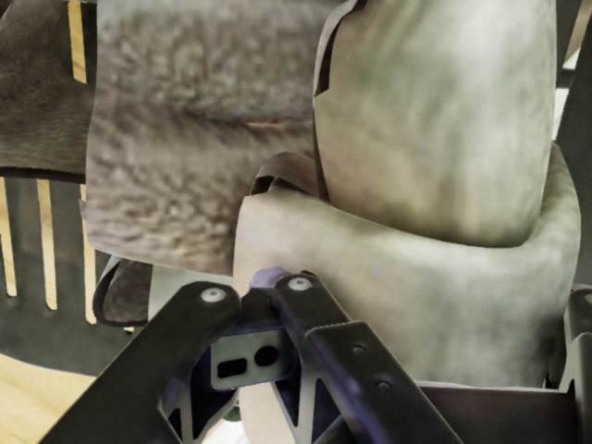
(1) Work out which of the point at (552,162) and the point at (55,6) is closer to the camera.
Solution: The point at (552,162)
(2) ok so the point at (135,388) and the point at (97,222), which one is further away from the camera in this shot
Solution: The point at (97,222)
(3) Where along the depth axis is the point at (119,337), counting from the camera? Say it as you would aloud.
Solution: Thirty-nine centimetres
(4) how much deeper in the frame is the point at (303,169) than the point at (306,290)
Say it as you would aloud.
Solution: Five centimetres
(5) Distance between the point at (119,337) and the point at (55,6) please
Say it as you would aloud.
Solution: Twenty-two centimetres
